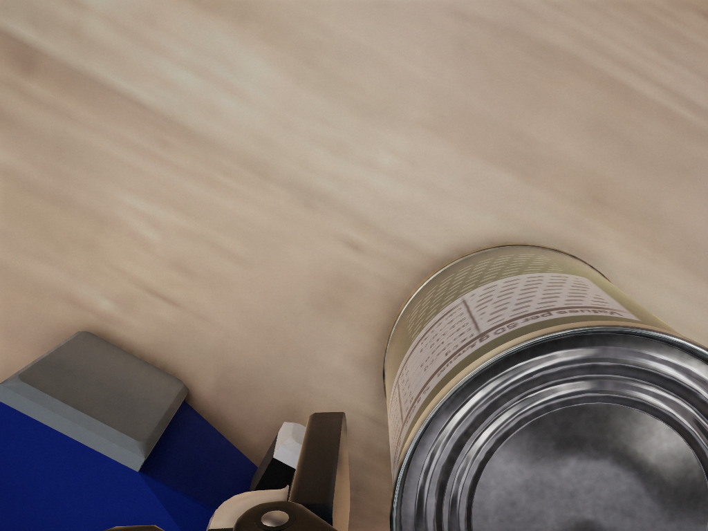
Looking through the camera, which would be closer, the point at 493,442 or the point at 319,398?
the point at 493,442

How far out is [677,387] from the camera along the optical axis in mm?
126

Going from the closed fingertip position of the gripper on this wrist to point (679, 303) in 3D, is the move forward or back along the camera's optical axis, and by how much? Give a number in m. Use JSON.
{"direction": "forward", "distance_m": 0.034}

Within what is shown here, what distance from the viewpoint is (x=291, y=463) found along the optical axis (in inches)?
6.88

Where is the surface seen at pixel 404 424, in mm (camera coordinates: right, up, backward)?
(9, -28, -140)

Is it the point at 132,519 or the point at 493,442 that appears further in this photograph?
the point at 132,519

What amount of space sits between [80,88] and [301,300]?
7.4cm

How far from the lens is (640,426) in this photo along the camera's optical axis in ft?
0.420

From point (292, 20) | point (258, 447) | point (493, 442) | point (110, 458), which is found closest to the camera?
point (493, 442)

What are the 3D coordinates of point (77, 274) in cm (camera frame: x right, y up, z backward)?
(-7.0, -0.2, -20.0)

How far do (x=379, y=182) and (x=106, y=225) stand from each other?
0.069 metres

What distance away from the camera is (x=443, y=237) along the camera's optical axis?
7.73 inches

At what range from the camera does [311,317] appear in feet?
0.659

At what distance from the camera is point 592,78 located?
0.617ft

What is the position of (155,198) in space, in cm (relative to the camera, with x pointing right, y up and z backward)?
(-4.9, 1.7, -19.5)

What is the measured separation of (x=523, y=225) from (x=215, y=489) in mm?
96

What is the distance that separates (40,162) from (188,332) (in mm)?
55

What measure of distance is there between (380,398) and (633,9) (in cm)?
11.3

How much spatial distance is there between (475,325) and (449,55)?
0.075 metres

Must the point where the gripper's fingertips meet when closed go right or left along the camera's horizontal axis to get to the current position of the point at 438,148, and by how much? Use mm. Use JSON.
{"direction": "left", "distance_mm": 19}

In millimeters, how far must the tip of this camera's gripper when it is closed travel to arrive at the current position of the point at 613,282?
52

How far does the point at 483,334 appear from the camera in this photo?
13.7 centimetres

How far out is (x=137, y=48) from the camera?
18.8cm

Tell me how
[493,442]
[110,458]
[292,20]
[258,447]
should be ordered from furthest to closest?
[258,447], [292,20], [110,458], [493,442]

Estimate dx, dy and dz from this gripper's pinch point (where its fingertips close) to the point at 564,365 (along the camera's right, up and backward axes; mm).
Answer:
(-6, 18, 39)

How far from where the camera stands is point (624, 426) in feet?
0.420

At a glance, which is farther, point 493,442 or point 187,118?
point 187,118
